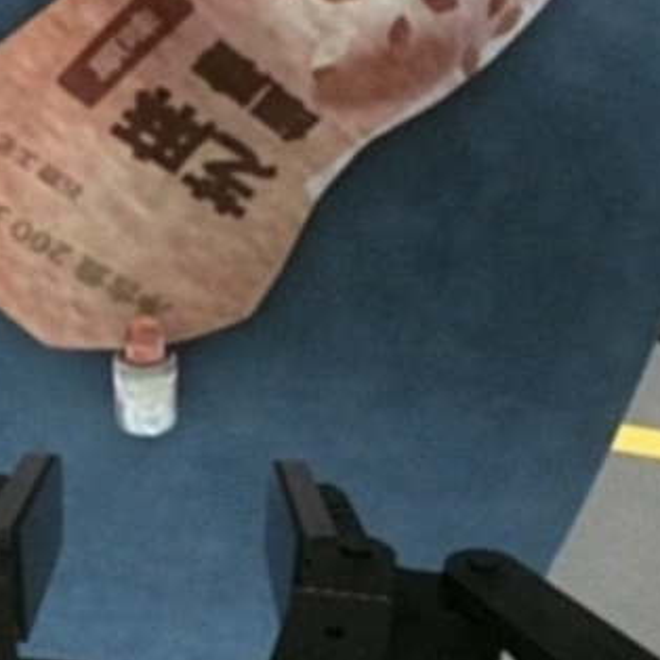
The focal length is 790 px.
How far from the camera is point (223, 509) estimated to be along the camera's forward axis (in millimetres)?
263

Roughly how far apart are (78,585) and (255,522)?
7.0cm

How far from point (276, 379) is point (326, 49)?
106 mm

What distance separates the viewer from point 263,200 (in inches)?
8.01

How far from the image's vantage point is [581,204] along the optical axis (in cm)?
23.6

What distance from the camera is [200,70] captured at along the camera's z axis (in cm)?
17.7

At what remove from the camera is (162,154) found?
188 mm

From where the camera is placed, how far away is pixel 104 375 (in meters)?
0.235

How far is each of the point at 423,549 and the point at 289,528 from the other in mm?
168

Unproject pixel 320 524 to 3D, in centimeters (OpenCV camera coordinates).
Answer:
(-0.1, 3.1, 12.6)

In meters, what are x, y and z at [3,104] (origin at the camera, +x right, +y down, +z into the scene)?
(-0.083, -0.058, 0.185)

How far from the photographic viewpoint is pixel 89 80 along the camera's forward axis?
0.182 metres

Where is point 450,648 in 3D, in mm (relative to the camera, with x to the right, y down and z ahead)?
(19, 46, 109)

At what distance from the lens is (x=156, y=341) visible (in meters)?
0.213

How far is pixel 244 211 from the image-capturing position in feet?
0.667
